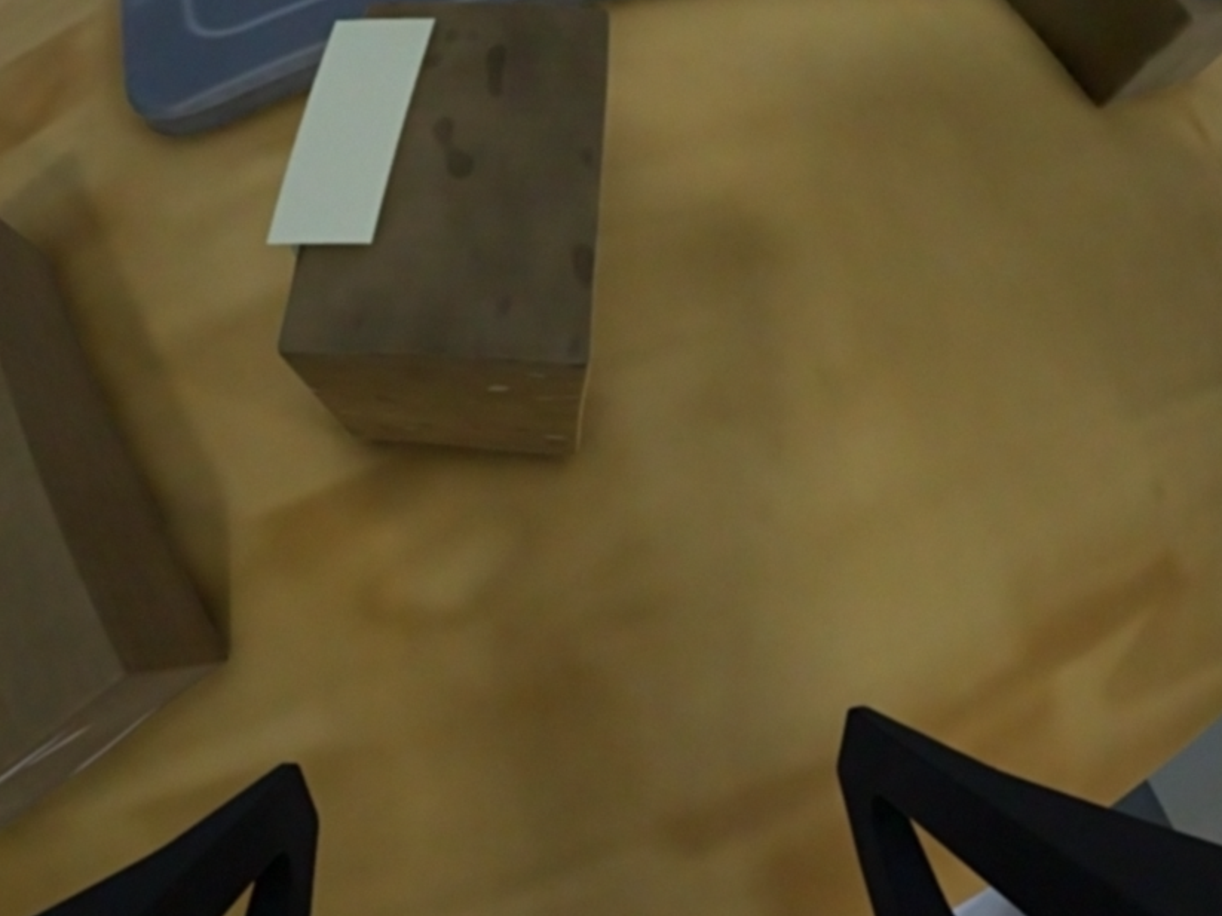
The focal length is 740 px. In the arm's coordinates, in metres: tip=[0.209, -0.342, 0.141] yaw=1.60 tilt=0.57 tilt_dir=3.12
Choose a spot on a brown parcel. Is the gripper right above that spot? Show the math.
Brown parcel: pixel (426, 300)
Where the gripper would land: (562, 708)
Error right in the picture ≈ -0.024 m
Error up in the picture ≈ 0.097 m
Picture right, in the arm's axes = (cos(yaw), sin(yaw)) = (cos(1.60), sin(1.60)) = (-0.029, 1.000)
Picture up, in the arm's axes = (-sin(yaw), cos(yaw)) = (-1.000, -0.029)
Move = error right * picture right + error up * picture up = -0.024 * (-0.029, 1.000) + 0.097 * (-1.000, -0.029) = (-0.096, -0.027) m
New position = tip + move = (0.209, -0.342) + (-0.096, -0.027) = (0.113, -0.369) m
Length of the move = sqrt((-0.096)^2 + (-0.027)^2) = 0.100 m
Lined up (within 0.02 m)? 0.100 >= 0.02, so no
